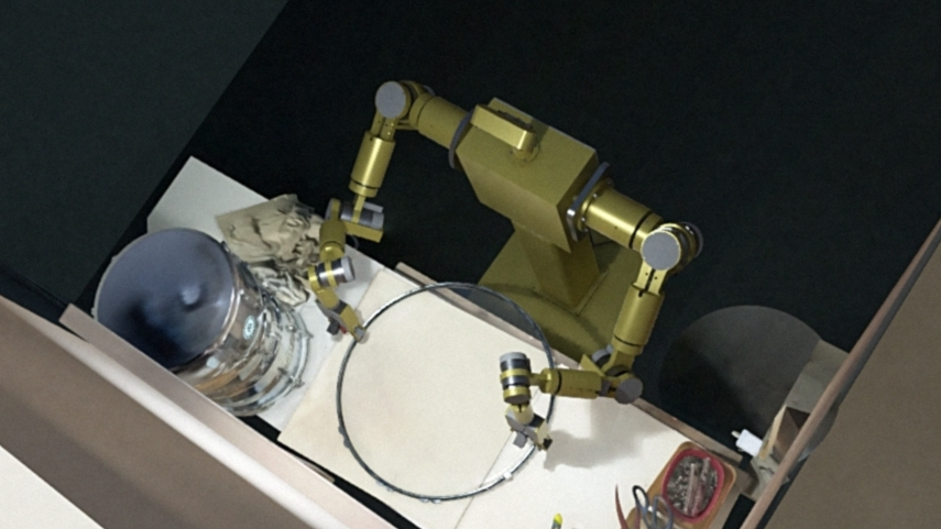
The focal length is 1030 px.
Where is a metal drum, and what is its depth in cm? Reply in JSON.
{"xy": [164, 291], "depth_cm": 252.2}
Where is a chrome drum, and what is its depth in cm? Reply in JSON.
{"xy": [287, 361], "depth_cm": 279.0}
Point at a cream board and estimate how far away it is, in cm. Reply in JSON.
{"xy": [318, 432], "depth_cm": 281.0}
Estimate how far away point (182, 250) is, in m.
2.543
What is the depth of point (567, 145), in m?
2.408
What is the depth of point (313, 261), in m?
2.944
